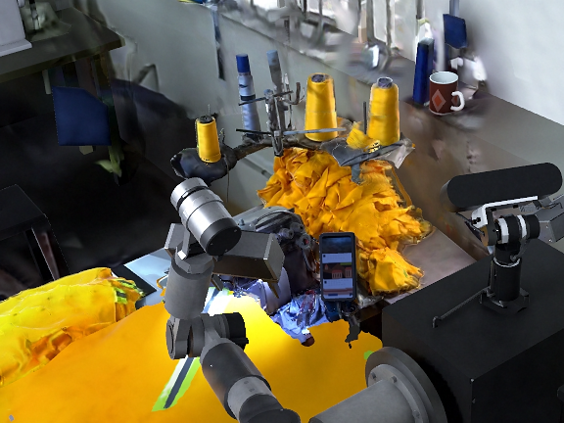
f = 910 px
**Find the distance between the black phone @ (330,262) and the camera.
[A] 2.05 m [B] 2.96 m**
[A]

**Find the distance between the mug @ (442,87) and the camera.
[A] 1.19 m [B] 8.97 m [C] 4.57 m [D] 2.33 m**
[D]

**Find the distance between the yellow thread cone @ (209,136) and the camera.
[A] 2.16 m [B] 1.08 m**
[A]

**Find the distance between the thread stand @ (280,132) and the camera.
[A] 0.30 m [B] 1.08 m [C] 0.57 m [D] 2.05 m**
[D]

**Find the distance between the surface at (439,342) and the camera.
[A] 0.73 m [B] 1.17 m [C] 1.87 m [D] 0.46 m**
[B]

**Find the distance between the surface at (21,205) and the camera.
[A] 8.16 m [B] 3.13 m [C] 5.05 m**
[B]

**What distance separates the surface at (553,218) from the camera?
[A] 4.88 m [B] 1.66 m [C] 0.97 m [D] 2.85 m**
[B]

